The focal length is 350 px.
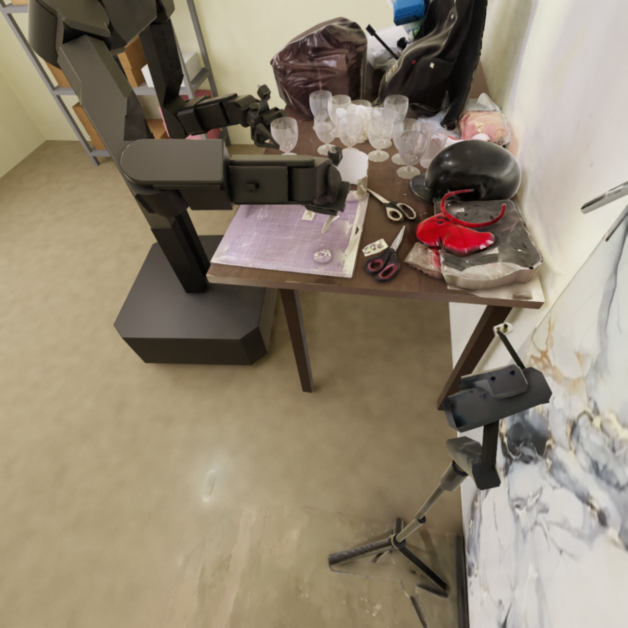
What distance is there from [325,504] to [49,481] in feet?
3.433

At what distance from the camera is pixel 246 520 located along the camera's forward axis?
3.956 feet

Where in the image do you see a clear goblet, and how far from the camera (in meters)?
(322, 118), 1.100 meters

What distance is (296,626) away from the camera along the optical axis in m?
1.033

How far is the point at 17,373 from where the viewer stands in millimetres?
1629

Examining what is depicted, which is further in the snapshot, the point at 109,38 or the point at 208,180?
the point at 109,38

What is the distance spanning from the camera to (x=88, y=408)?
4.911 ft

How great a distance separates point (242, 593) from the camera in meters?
1.087

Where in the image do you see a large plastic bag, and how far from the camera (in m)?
[335,56], 1.168 m

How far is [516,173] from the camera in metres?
0.872

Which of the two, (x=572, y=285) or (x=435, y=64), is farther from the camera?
(x=435, y=64)

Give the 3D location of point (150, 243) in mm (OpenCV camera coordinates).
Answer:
(-985, -428, 2120)

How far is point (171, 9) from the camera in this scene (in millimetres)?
966

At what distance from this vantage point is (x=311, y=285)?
0.806 meters

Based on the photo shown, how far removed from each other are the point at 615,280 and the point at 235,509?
1.249 m

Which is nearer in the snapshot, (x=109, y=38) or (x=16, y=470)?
(x=109, y=38)

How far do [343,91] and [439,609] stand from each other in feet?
5.454

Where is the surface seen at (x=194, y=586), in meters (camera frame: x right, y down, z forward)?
(-0.378, 0.859, 1.107)

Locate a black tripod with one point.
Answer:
(470, 407)

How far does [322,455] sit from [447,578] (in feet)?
1.737
